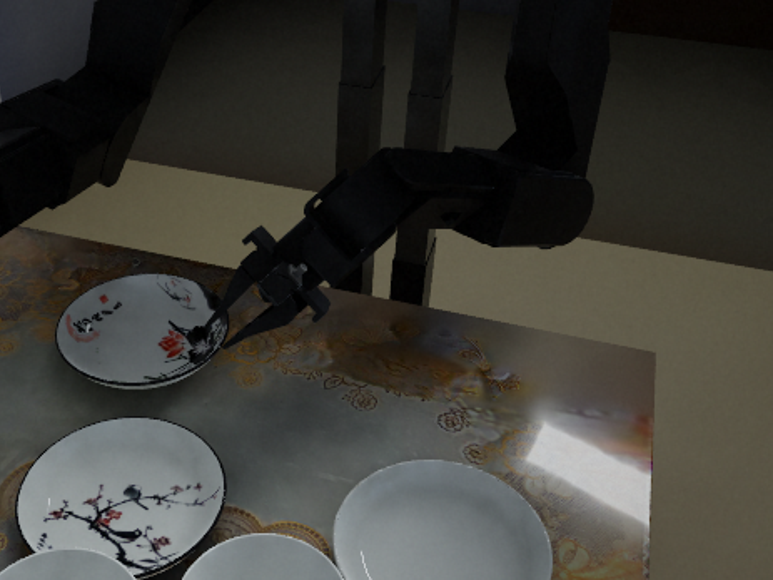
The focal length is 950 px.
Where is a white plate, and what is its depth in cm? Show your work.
Position in the image: (137, 350)
Endpoints: (55, 331), (228, 331)
Apparent span = 228 − 55 = 173 px
True span ≈ 18.3 cm
Depth = focal length × true span / apparent span = 950 × 18.3 / 173 = 100.5 cm
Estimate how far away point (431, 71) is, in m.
1.201
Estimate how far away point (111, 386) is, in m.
0.978
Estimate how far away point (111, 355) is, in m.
1.005
